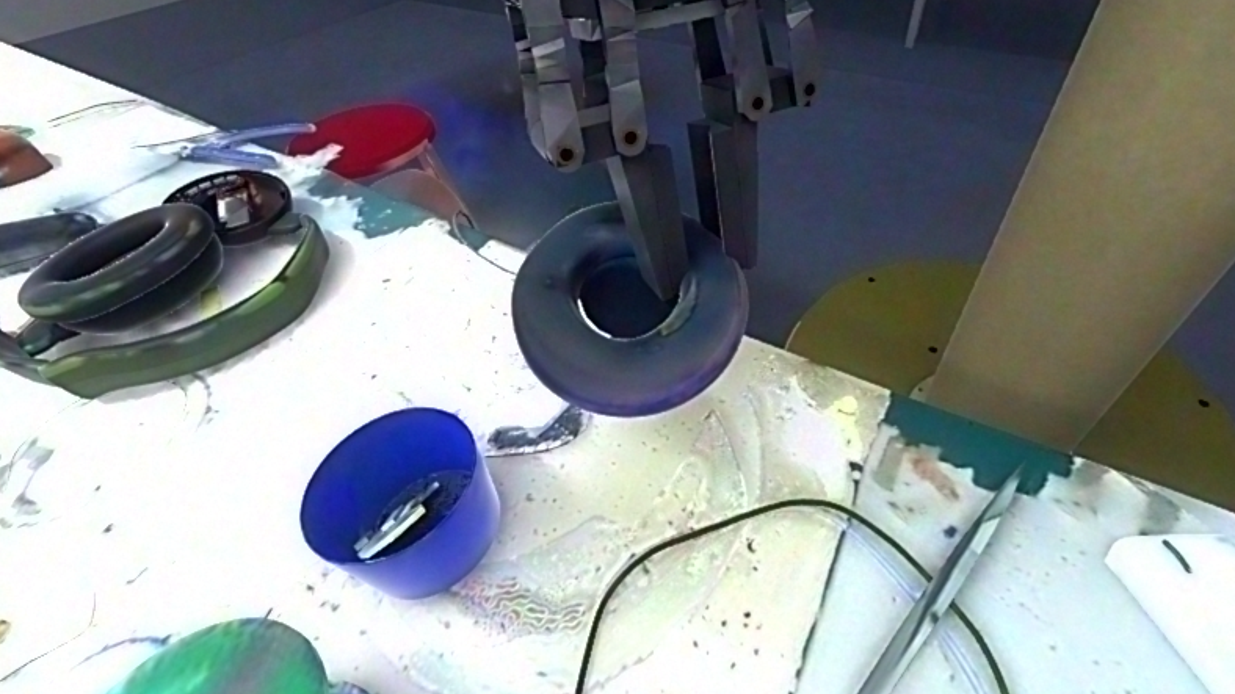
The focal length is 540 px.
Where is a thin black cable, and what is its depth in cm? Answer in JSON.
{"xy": [814, 503], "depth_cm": 24.1}
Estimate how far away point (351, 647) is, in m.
0.212
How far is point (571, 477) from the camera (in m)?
0.260
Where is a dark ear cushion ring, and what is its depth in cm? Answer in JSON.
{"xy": [641, 353], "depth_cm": 16.8}
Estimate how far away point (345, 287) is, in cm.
36.9
